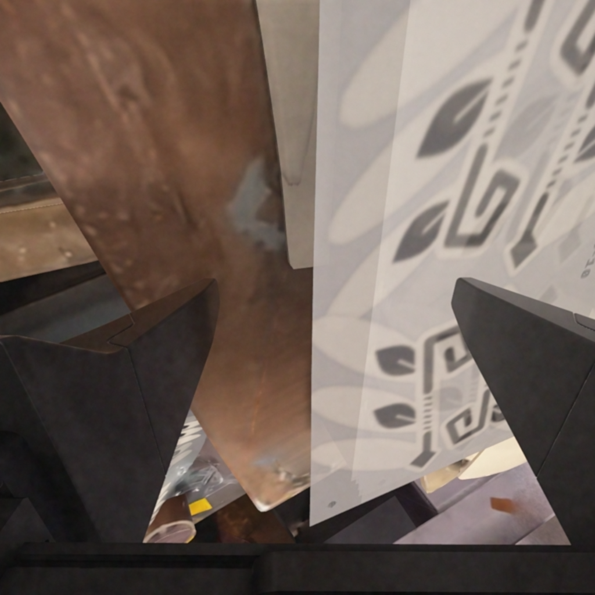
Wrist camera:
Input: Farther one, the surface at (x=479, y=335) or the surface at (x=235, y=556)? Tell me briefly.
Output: Probably the surface at (x=479, y=335).
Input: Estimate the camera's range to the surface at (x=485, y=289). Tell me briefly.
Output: Roughly 9.7 centimetres.
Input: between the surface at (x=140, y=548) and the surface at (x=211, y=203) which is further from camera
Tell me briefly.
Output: The surface at (x=211, y=203), by depth.
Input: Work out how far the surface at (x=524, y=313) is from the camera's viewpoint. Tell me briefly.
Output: Roughly 8.1 centimetres from the viewpoint.
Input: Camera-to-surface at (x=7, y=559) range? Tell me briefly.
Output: 4.2 centimetres.
